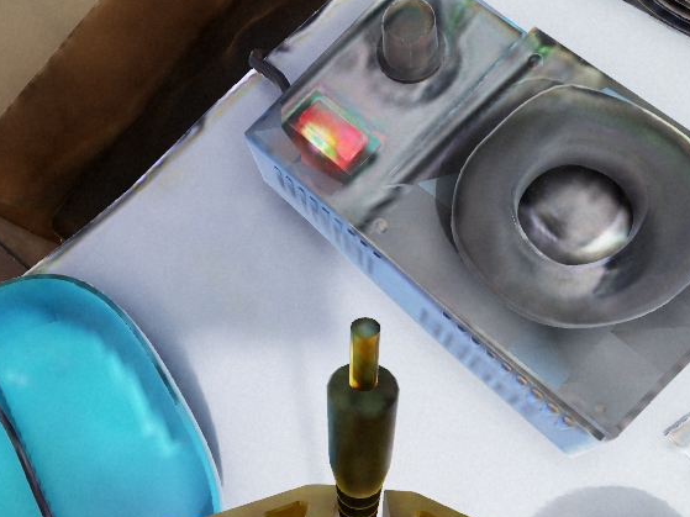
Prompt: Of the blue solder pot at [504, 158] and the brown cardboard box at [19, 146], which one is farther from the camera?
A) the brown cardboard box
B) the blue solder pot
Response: A)

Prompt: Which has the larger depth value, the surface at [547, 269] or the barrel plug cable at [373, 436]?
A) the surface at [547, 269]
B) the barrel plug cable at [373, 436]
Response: A)

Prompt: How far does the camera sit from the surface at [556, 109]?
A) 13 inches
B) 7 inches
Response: B)

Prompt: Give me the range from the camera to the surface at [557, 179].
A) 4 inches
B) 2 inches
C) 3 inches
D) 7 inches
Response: D)

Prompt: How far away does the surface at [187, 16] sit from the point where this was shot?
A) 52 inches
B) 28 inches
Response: B)

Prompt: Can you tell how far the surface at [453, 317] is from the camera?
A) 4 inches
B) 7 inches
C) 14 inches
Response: B)

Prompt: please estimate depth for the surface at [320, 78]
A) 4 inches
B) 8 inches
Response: B)

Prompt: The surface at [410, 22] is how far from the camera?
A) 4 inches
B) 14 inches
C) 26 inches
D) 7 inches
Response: D)

